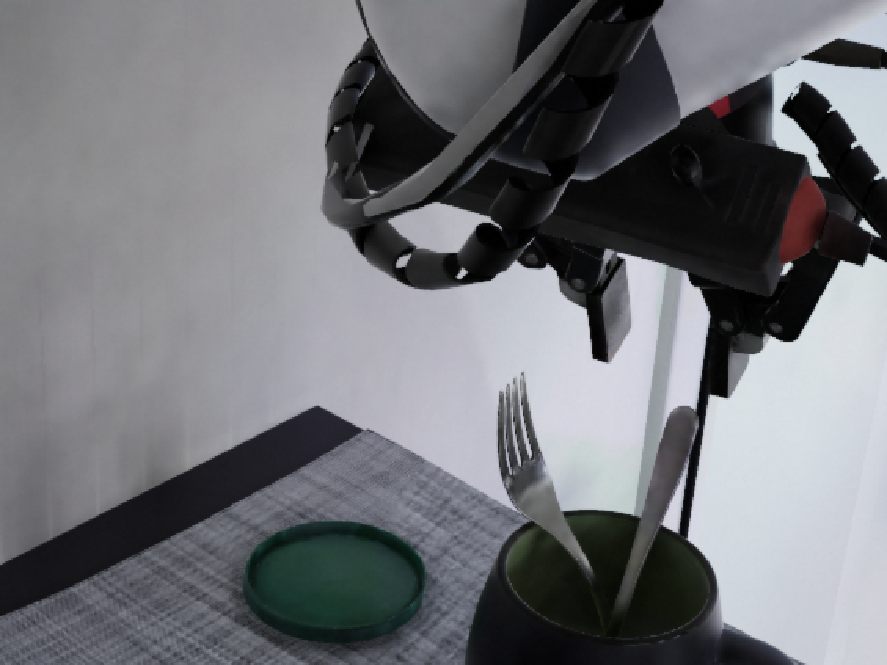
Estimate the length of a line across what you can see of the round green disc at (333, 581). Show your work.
Real size ≈ 8.7 cm
Edge pixels: (243, 581), (427, 581)
Size in pixels = 427 - 243 = 184 px
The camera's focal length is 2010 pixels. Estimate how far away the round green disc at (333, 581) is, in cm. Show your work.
Distance from the camera = focal length × real size / size in pixels = 2010 × 8.7 / 184 = 95.0 cm
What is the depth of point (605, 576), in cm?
84.8
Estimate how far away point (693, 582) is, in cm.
81.7
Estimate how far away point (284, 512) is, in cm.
100.7
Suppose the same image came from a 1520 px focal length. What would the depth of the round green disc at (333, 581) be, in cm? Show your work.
Distance from the camera = focal length × real size / size in pixels = 1520 × 8.7 / 184 = 71.9 cm
